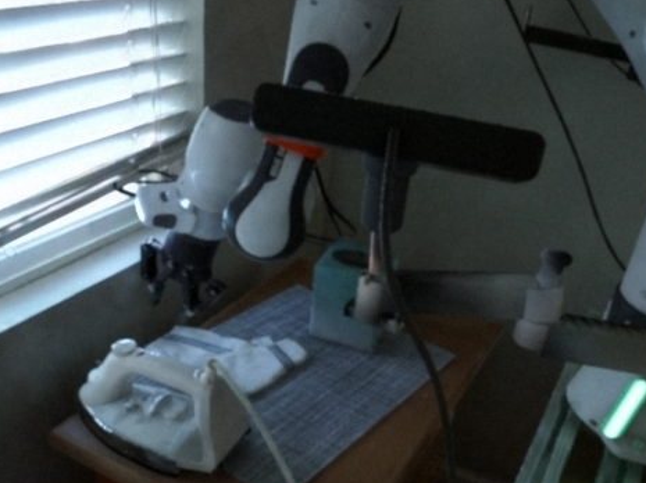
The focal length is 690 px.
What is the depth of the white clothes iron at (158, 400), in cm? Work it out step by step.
Actual span ≈ 20.0 cm
Edge pixels: (100, 360), (231, 452)
Span in the image = √((231 - 100)² + (452 - 360)²) = 160 px
Depth = focal length × actual span / span in the image = 690 × 20.0 / 160 = 86.2 cm
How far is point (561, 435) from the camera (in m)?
0.761
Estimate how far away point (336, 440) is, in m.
0.922
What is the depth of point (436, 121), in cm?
40.3
